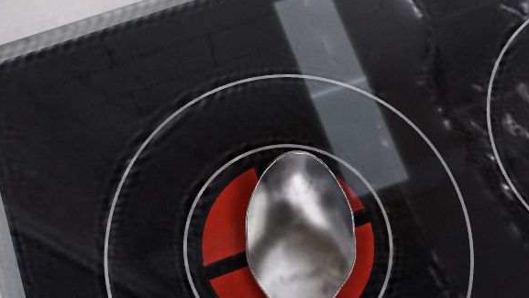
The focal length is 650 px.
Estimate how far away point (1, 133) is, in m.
0.200
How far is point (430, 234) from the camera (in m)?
0.191
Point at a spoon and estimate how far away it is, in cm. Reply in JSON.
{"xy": [280, 252], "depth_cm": 18.8}
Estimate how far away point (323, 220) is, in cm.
18.9
